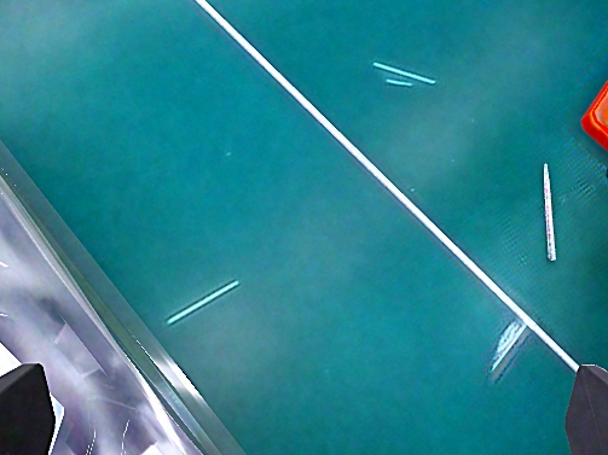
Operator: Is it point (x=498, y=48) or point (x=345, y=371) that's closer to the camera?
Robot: point (x=345, y=371)
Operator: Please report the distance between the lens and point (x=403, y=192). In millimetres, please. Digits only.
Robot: 346
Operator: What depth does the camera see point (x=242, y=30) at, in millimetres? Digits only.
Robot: 352
